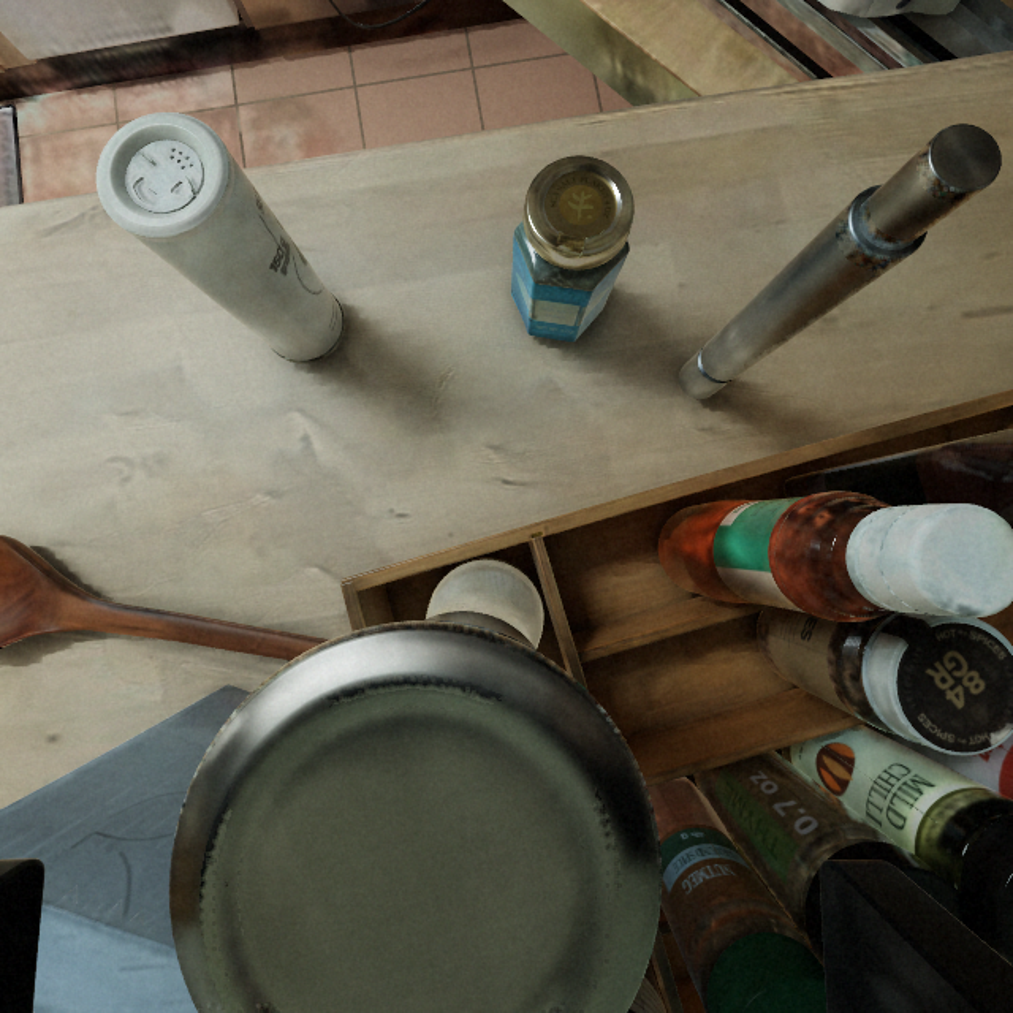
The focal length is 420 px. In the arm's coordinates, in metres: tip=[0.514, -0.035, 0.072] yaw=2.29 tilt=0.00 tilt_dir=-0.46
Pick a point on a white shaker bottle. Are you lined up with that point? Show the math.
White shaker bottle: at (163, 154)
Where the gripper would land: (475, 708)
Gap right in the picture ≈ -0.121 m
Gap up in the picture ≈ 0.188 m
Picture right, in the arm's axes = (cos(yaw), sin(yaw)) = (cos(2.29), sin(2.29)) = (-0.659, 0.752)
Picture up, in the arm's axes = (-sin(yaw), cos(yaw)) = (-0.752, -0.659)
Move = gap right × picture right + gap up × picture up = -0.121 × (-0.659, 0.752) + 0.188 × (-0.752, -0.659) = (-0.062, -0.215) m
New position = tip + move = (0.514, -0.035) + (-0.062, -0.215) = (0.452, -0.250) m
Length of the move = √((-0.062)² + (-0.215)²) = 0.224 m
Lined up (within 0.02 m)? 0.224 ≥ 0.02, so no
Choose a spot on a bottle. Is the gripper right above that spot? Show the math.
Bottle: at (754, 556)
Where the gripper would land: (475, 708)
Gap right in the picture ≈ 0.099 m
Gap up in the picture ≈ 0.038 m
Picture right, in the arm's axes = (cos(yaw), sin(yaw)) = (cos(2.29), sin(2.29)) = (-0.659, 0.752)
Picture up, in the arm's axes = (-sin(yaw), cos(yaw)) = (-0.752, -0.659)
Move = gap right × picture right + gap up × picture up = 0.099 × (-0.659, 0.752) + 0.038 × (-0.752, -0.659) = (-0.094, 0.049) m
New position = tip + move = (0.514, -0.035) + (-0.094, 0.049) = (0.420, 0.014) m
Length of the move = √((-0.094)² + 0.049²) = 0.106 m
Lined up (within 0.02 m)? 0.106 ≥ 0.02, so no
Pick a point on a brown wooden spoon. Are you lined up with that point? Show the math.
Brown wooden spoon: at (51, 611)
Where the gripper would land: (475, 708)
Gap right in the picture ≈ -0.255 m
Gap up in the picture ≈ 0.002 m
Picture right, in the arm's axes = (cos(yaw), sin(yaw)) = (cos(2.29), sin(2.29)) = (-0.659, 0.752)
Picture up, in the arm's axes = (-sin(yaw), cos(yaw)) = (-0.752, -0.659)
Move = gap right × picture right + gap up × picture up = -0.255 × (-0.659, 0.752) + 0.002 × (-0.752, -0.659) = (0.167, -0.193) m
New position = tip + move = (0.514, -0.035) + (0.167, -0.193) = (0.681, -0.228) m
Length of the move = √(0.167² + (-0.193)²) = 0.255 m
Lined up (within 0.02 m)? 0.255 ≥ 0.02, so no
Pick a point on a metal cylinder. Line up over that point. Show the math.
Metal cylinder: at (857, 244)
Where the gripper would land: (475, 708)
Gap right in the picture ≈ 0.118 m
Gap up in the picture ≈ 0.136 m
Picture right, in the arm's axes = (cos(yaw), sin(yaw)) = (cos(2.29), sin(2.29)) = (-0.659, 0.752)
Picture up, in the arm's axes = (-sin(yaw), cos(yaw)) = (-0.752, -0.659)
Move = gap right × picture right + gap up × picture up = 0.118 × (-0.659, 0.752) + 0.136 × (-0.752, -0.659) = (-0.180, -0.001) m
New position = tip + move = (0.514, -0.035) + (-0.180, -0.001) = (0.334, -0.036) m
Length of the move = √((-0.180)² + (-0.001)²) = 0.180 m
Lined up before the move (within 0.02 m)? 0.180 ≥ 0.02, so no
